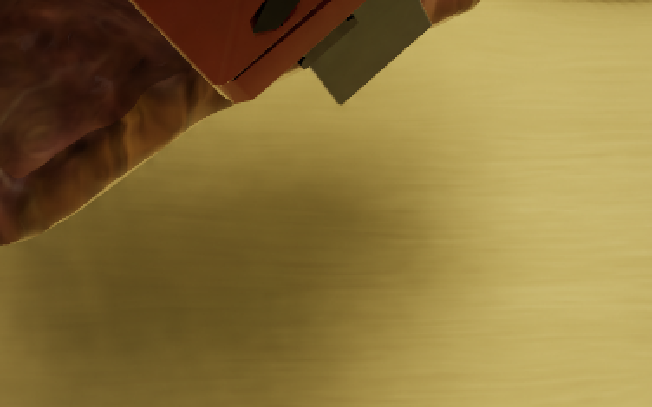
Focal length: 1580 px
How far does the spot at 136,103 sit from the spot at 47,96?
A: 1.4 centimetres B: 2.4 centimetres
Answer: A: 1.4 centimetres
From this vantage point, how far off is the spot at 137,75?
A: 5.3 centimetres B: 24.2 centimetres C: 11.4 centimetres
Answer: B: 24.2 centimetres
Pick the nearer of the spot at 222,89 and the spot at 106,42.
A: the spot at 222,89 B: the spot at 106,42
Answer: A: the spot at 222,89
